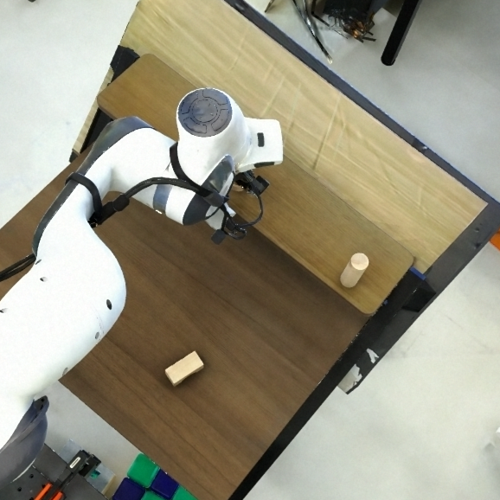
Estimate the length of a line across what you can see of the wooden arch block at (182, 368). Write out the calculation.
True size ≈ 6.3 cm
Edges: (168, 378), (199, 358)
Size in pixels = √((199 − 168)² + (378 − 358)²) = 37 px
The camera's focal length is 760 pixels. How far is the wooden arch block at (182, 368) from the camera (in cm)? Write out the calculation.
Depth = focal length × true size / size in pixels = 760 × 6.3 / 37 = 129.4 cm
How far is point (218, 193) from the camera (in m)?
0.98
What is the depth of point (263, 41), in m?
1.33
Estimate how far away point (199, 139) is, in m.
0.96
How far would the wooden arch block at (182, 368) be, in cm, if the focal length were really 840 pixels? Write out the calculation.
Depth = focal length × true size / size in pixels = 840 × 6.3 / 37 = 143.0 cm
